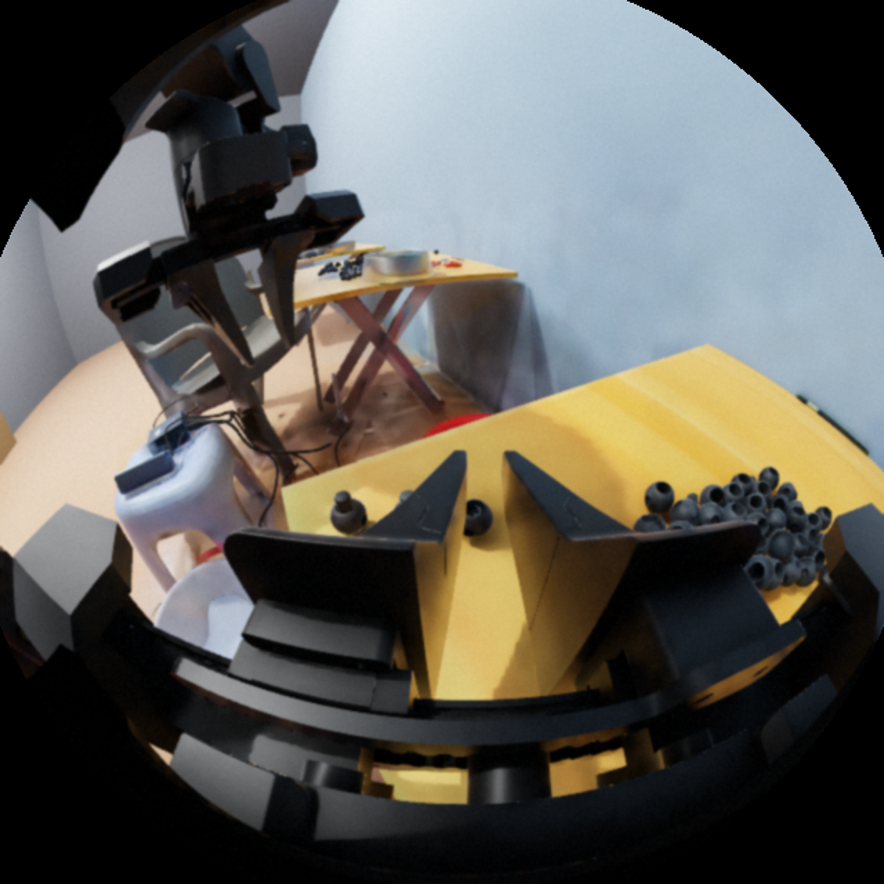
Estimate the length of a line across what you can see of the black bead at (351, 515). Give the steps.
Actual size ≈ 1.7 cm
Opposite edges: (330, 515), (367, 515)
Apparent size = 367 - 330 = 37 px
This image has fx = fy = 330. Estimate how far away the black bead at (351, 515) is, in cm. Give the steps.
Distance = focal length · actual size / apparent size = 330 · 1.7 / 37 = 15.2 cm
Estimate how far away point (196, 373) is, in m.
0.705
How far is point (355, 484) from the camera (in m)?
0.179
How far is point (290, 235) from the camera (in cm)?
16.1
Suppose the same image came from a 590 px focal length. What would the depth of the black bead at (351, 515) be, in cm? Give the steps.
Distance = focal length · actual size / apparent size = 590 · 1.7 / 37 = 27.1 cm
